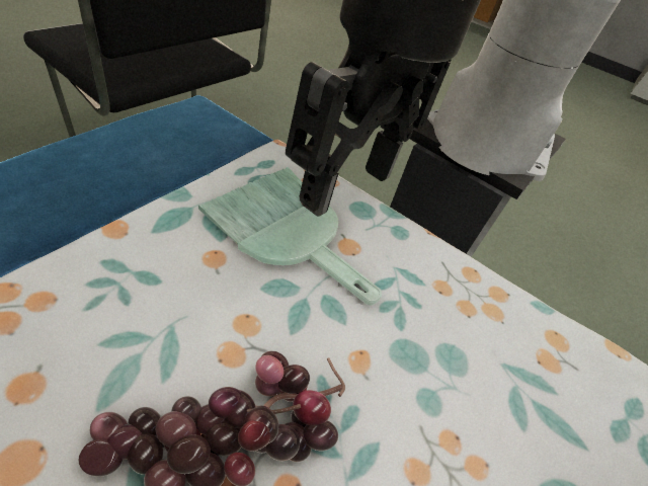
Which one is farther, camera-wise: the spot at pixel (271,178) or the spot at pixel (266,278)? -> spot at pixel (271,178)
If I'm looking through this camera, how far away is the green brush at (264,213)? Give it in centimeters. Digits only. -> 40.6
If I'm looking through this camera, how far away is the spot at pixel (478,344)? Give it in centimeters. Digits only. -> 35.2
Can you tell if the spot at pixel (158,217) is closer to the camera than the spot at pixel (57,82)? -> Yes.
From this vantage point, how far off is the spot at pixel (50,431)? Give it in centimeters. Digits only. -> 25.0
